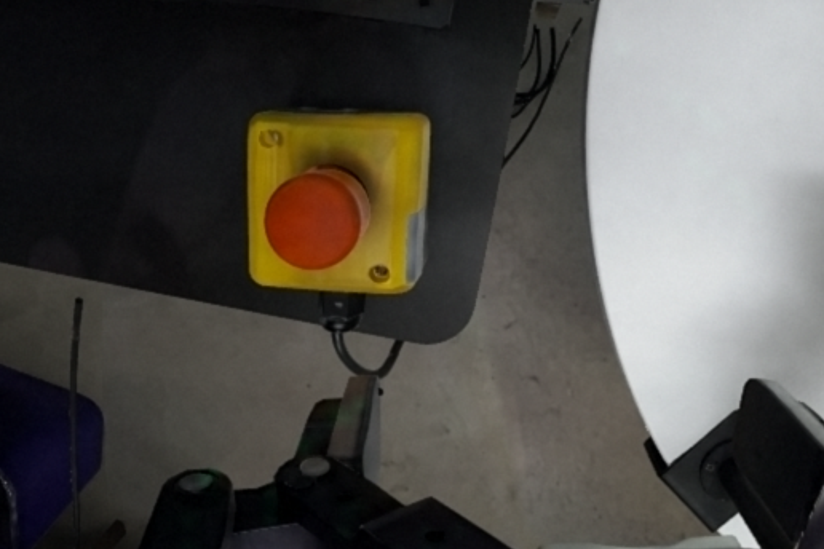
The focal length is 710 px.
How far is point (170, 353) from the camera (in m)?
1.297
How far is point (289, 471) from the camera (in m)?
0.110
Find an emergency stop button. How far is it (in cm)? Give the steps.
Pixel: (324, 201)
Edges: (282, 183), (351, 252)
Size in the image = √((351 − 282)² + (252 − 183)²) = 98 px
Real size ≈ 3.6 cm
Depth = focal length × real size ÷ size in the image = 710 × 3.6 ÷ 98 = 26.1 cm
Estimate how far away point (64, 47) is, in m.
0.342
